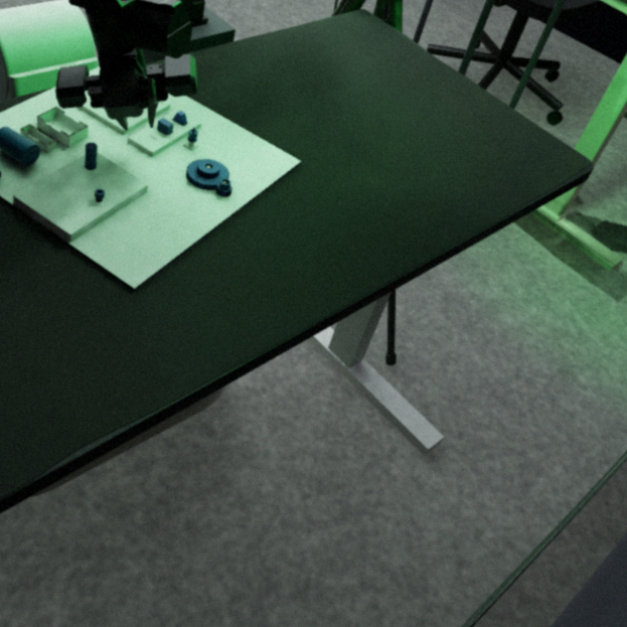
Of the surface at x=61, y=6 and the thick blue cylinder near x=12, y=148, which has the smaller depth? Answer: thick blue cylinder near x=12, y=148
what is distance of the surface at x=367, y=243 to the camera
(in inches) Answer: 44
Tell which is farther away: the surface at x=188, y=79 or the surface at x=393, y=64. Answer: surface at x=393, y=64
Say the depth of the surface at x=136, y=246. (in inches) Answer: 39
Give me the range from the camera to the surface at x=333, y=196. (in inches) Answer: 46
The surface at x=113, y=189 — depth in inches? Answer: 41
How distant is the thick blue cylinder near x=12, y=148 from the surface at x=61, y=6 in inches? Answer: 18
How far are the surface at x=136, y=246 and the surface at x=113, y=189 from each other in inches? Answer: 4
